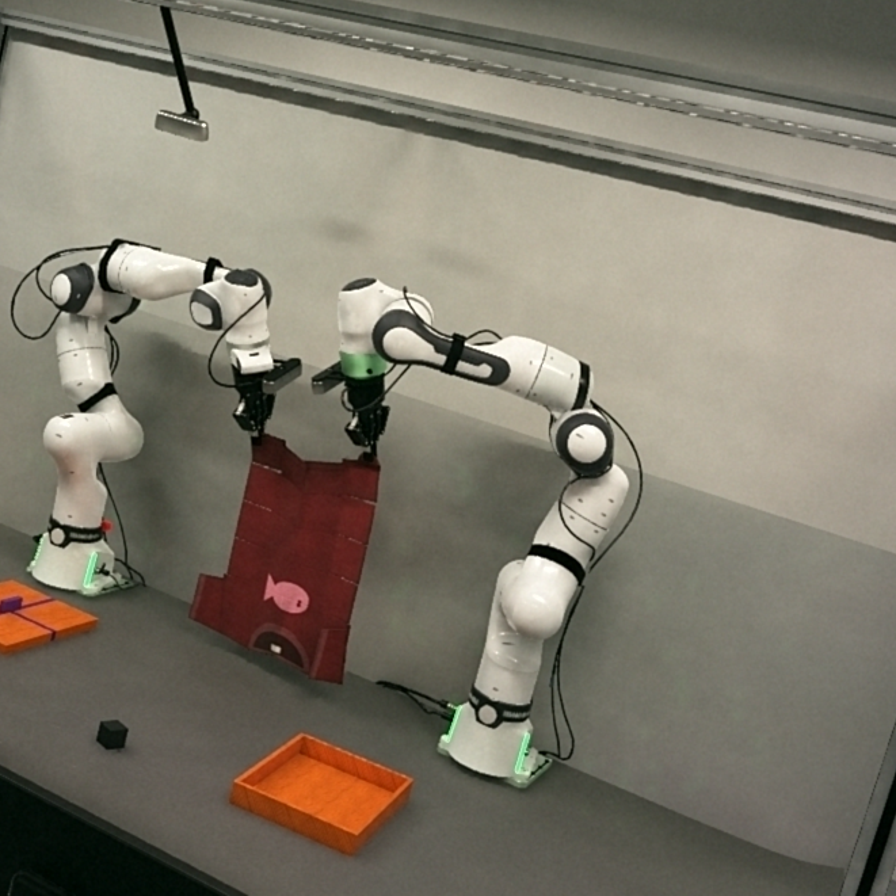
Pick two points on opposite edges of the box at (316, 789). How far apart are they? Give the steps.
True span ≈ 23.9 cm
Edge pixels: (256, 764), (387, 820)
Apparent span = sqrt((387 - 256)^2 + (820 - 764)^2) = 142 px
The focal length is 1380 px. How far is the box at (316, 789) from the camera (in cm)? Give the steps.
Distance = focal length * true span / apparent span = 1380 * 23.9 / 142 = 232.3 cm
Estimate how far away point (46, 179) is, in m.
3.42
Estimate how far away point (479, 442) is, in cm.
291.7
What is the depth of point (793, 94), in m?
1.42
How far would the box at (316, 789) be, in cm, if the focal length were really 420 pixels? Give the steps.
Distance = focal length * true span / apparent span = 420 * 23.9 / 142 = 70.7 cm
